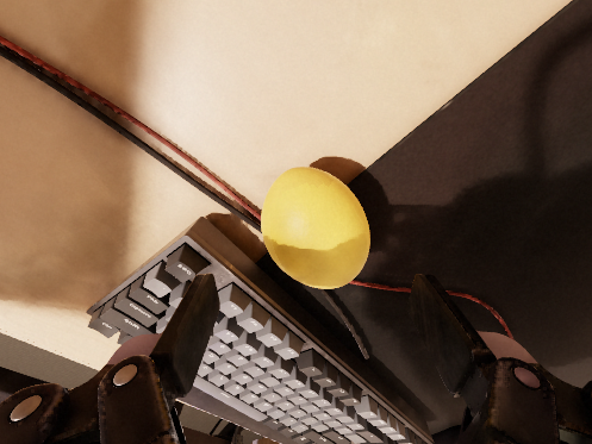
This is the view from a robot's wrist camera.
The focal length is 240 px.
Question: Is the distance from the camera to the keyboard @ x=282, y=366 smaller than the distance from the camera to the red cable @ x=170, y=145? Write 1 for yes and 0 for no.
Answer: 0

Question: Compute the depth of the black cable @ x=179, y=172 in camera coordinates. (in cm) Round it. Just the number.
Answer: 14

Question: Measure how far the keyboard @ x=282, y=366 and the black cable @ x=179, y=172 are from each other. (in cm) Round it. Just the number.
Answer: 16

